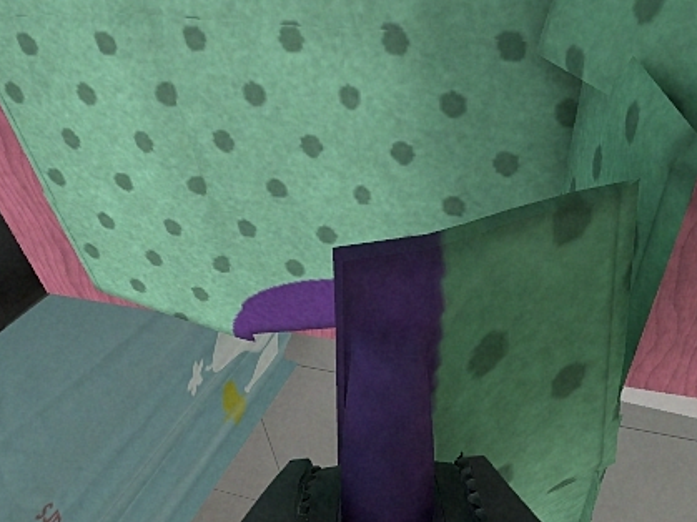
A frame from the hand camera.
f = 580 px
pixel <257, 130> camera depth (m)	0.222
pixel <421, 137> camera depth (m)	0.196
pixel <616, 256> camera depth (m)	0.103
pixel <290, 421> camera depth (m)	1.837
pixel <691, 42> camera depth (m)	0.112
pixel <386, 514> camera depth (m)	0.074
